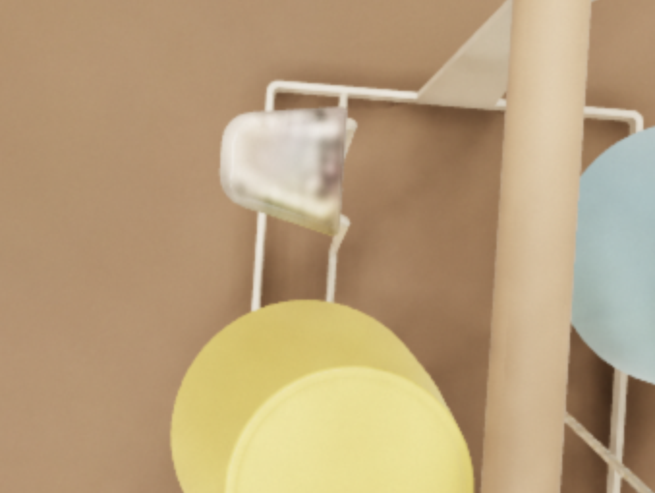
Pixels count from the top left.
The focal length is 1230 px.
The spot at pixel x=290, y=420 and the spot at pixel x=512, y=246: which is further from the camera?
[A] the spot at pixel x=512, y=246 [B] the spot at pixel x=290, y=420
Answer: B
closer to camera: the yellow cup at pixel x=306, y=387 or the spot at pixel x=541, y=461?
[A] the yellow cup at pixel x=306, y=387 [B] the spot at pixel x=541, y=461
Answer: B
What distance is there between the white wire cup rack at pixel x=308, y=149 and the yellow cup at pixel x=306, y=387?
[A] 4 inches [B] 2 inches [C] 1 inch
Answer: B
